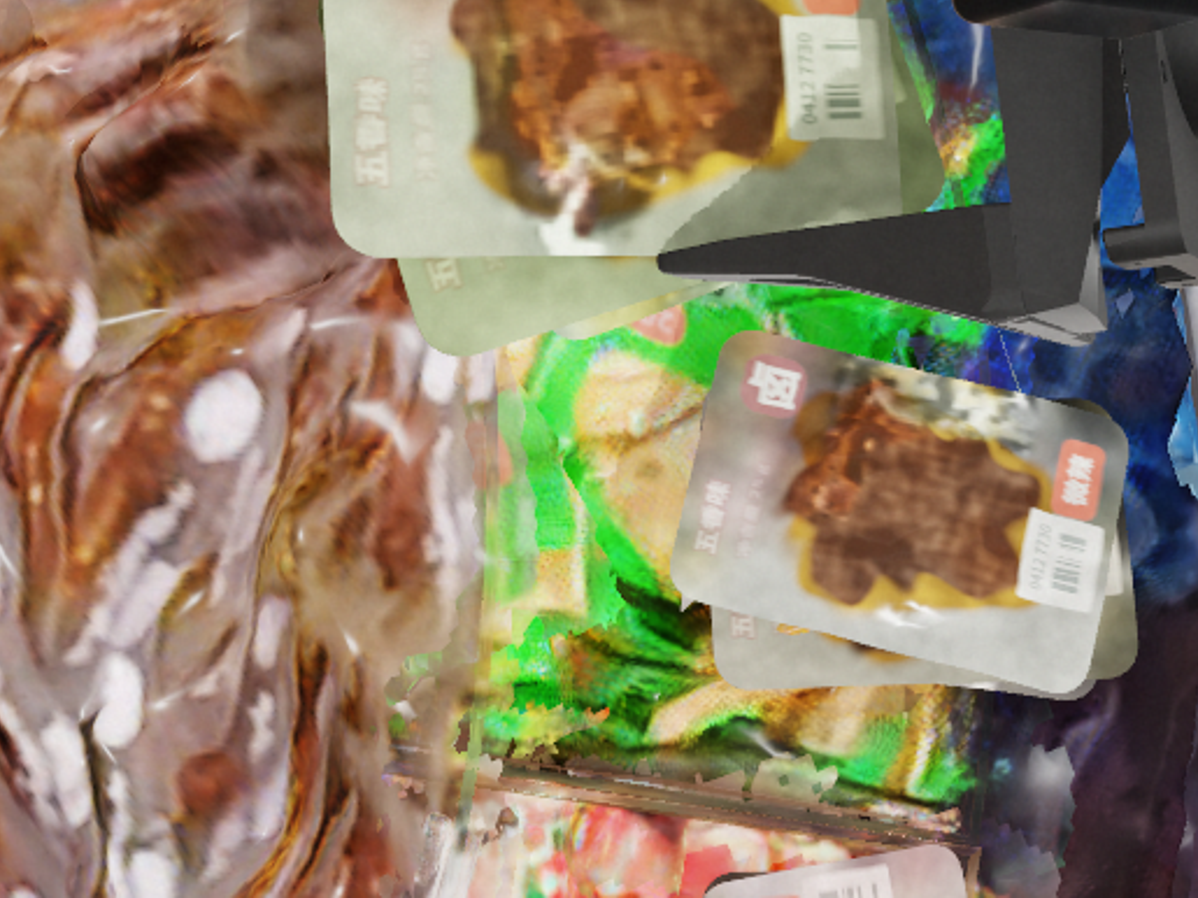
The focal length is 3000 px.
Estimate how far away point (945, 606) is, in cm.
78.0
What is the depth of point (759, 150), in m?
0.57
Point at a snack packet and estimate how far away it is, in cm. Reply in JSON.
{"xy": [910, 480], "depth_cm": 79.0}
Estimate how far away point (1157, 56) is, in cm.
50.5
